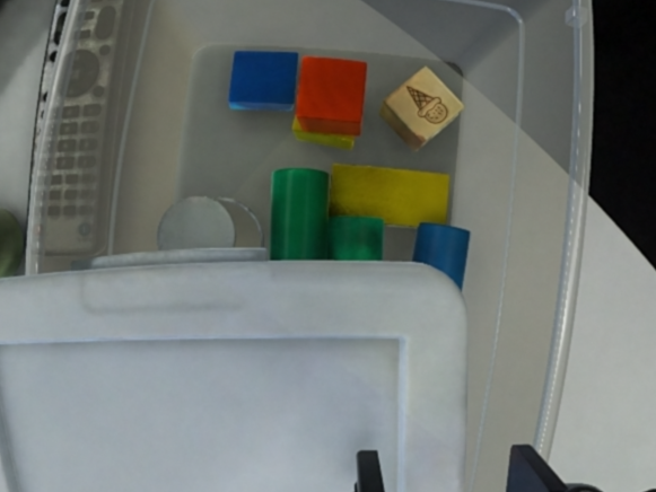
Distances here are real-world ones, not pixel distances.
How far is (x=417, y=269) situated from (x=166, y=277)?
0.264 feet

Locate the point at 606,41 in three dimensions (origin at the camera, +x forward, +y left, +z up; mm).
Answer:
(1037, -612, 497)

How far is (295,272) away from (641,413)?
0.262m

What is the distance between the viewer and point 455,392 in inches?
6.45

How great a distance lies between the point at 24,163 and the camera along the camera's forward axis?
0.966 feet

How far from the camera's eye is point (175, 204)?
0.787 feet

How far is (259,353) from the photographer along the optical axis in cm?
17.2

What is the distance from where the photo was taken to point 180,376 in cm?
17.3

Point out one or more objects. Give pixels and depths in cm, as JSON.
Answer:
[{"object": "flat yellow block", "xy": [410, 194], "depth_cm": 27.0}]

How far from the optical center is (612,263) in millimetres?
288

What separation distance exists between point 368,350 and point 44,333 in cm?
11.5

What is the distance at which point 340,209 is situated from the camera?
27.2 cm

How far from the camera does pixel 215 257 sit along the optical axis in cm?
17.6

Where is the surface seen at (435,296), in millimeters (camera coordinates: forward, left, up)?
(164, -34, -15)

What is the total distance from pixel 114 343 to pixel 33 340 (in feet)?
0.105
